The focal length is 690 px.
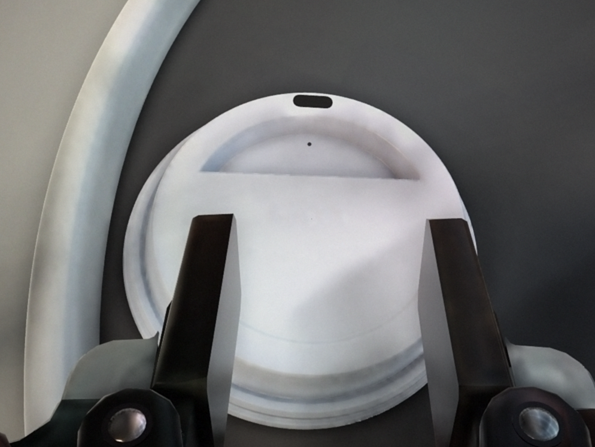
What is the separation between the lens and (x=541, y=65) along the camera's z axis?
0.216m

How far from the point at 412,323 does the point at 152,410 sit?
0.280 feet

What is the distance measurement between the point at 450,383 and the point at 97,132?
122 mm

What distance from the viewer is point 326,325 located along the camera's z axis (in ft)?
0.504

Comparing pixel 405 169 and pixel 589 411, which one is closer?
pixel 589 411

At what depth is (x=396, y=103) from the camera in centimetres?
20.5

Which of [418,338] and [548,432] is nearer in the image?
[548,432]

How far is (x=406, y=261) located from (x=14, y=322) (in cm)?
10.8

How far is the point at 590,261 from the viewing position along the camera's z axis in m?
0.186

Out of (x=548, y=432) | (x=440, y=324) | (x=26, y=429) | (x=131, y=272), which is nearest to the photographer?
(x=548, y=432)

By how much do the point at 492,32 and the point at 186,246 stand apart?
151mm

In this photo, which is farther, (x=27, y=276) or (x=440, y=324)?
(x=27, y=276)

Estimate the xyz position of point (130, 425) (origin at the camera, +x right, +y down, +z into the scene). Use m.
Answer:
(-0.019, 0.023, 0.078)

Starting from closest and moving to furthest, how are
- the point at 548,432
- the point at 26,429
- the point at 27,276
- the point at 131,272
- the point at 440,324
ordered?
the point at 548,432 → the point at 440,324 → the point at 26,429 → the point at 131,272 → the point at 27,276

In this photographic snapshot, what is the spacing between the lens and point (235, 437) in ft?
0.519

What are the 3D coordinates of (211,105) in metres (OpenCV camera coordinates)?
(-0.025, -0.034, 0.200)

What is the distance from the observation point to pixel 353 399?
15.6 cm

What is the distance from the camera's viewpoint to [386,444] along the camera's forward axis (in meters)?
0.160

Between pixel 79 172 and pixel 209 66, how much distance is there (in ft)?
0.180

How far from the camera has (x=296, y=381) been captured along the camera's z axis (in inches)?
5.90

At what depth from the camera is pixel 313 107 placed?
18.1 centimetres

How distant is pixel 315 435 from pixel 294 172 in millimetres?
64

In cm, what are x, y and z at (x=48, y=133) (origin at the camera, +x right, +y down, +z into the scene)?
(-7.9, -2.8, 21.8)
